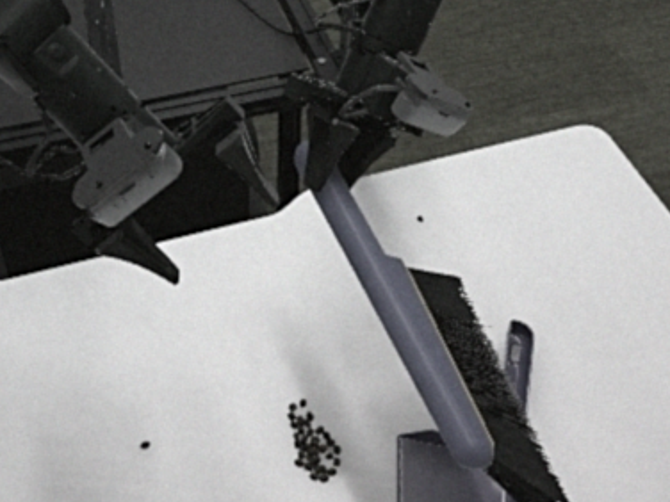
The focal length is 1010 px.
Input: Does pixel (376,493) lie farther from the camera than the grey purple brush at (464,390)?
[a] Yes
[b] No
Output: a
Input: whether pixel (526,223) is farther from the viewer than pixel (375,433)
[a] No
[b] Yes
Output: b
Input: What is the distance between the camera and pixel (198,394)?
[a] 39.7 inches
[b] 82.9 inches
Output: a
